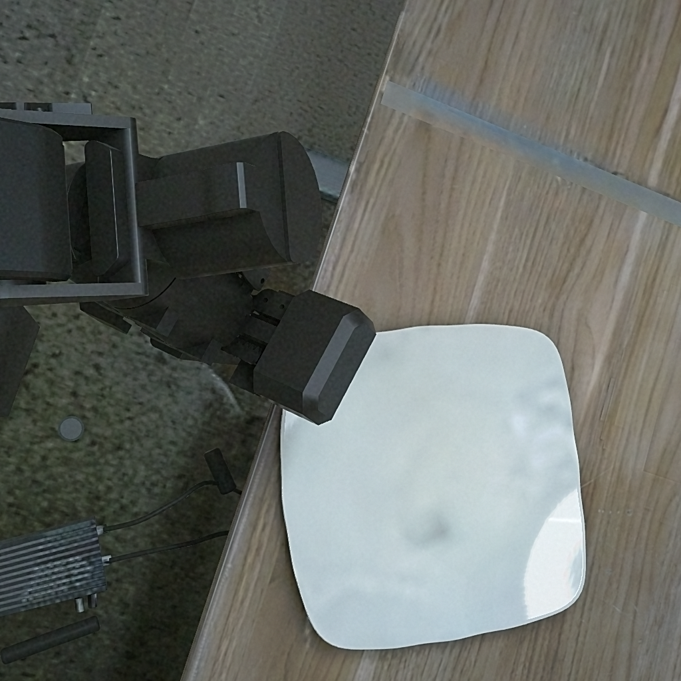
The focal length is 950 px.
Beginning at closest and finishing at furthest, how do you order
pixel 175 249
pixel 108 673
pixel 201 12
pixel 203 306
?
pixel 175 249, pixel 203 306, pixel 108 673, pixel 201 12

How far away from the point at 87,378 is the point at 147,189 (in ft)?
3.623

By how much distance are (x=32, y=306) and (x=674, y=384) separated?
1021 millimetres

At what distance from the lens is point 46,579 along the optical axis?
3.520 ft

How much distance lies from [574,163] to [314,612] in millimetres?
371

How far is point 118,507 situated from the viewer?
1451 mm

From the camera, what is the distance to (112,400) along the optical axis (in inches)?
57.45

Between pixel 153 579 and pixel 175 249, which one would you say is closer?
pixel 175 249

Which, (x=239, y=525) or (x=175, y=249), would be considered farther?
(x=239, y=525)

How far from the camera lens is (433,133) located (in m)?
0.680

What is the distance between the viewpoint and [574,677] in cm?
68.0

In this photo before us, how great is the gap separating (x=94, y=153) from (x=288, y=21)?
4.094ft

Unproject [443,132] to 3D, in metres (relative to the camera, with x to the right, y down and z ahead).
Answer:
(0.074, -0.149, 0.682)

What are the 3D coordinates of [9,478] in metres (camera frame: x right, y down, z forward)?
(-0.491, 0.205, 1.416)

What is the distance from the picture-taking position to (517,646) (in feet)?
2.203

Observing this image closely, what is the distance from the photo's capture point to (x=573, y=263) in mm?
701

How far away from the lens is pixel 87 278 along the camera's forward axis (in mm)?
437
